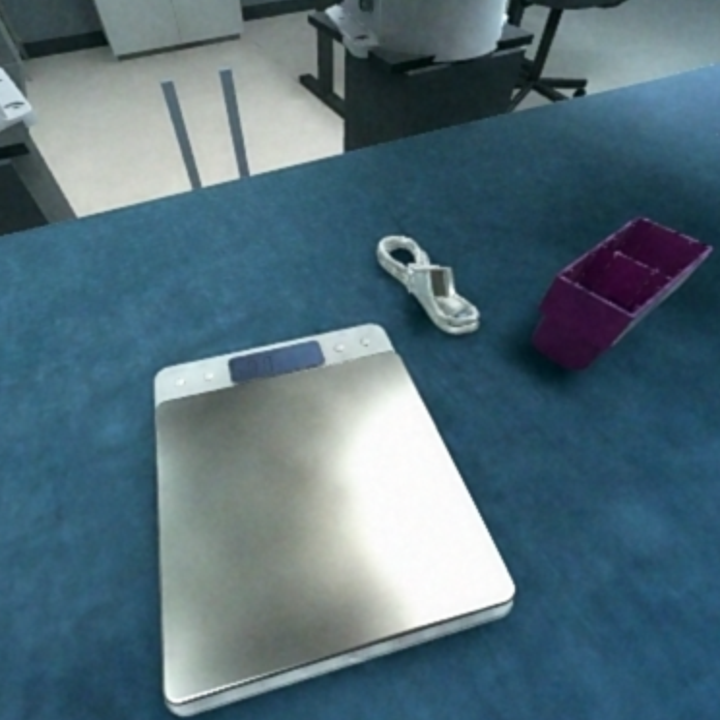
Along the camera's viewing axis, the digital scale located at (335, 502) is 0.12 m out.
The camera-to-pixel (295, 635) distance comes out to 0.10 m.
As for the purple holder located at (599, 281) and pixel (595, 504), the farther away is the purple holder located at (599, 281).
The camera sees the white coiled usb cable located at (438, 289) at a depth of 0.19 m.
